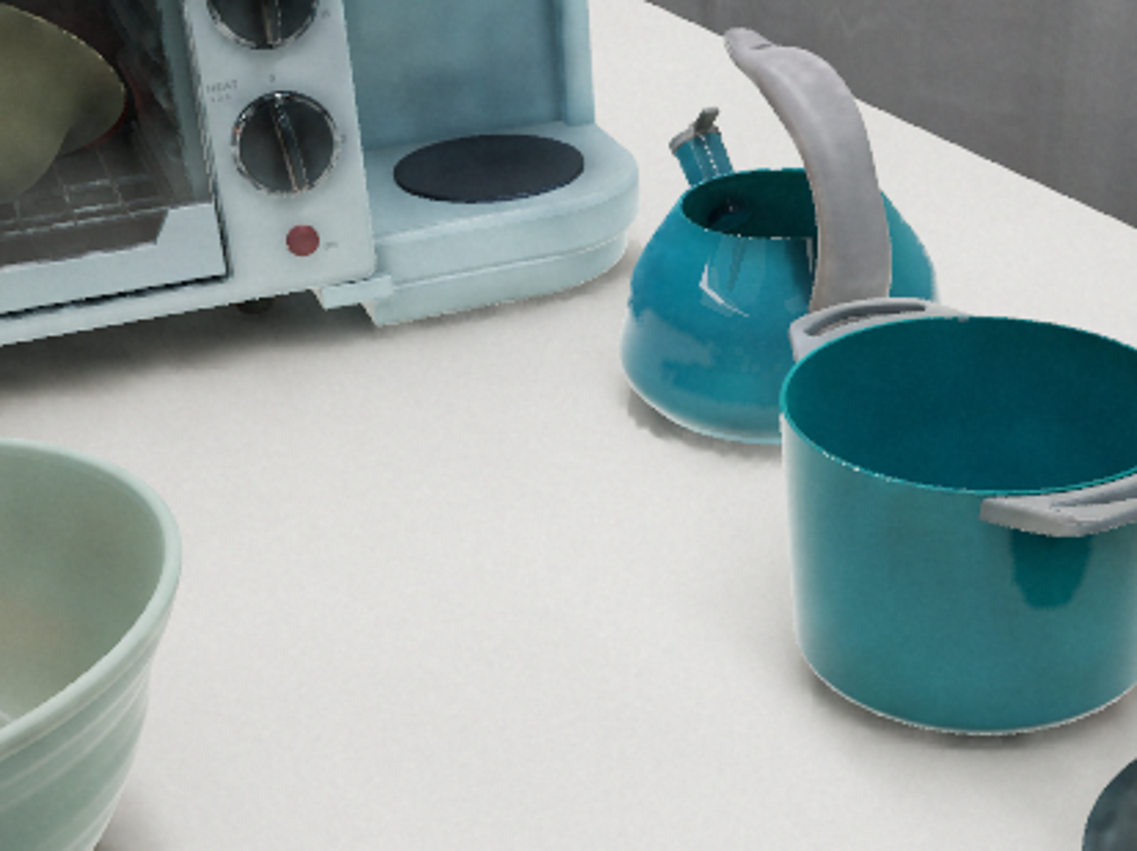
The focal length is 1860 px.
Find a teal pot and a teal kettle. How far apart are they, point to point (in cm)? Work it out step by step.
Teal pot: pixel (951, 469), depth ≈ 58.4 cm
Teal kettle: pixel (686, 345), depth ≈ 65.4 cm
Offset across the image ≈ 9.7 cm
Depth offset = 65.4 - 58.4 = 7.0 cm
Straight-line distance = √(offset across the image² + depth offset²) = √(9.7² + 7.0²) = 12.0 cm
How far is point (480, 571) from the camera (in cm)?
59.5
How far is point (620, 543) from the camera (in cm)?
60.8
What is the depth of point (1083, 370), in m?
0.556
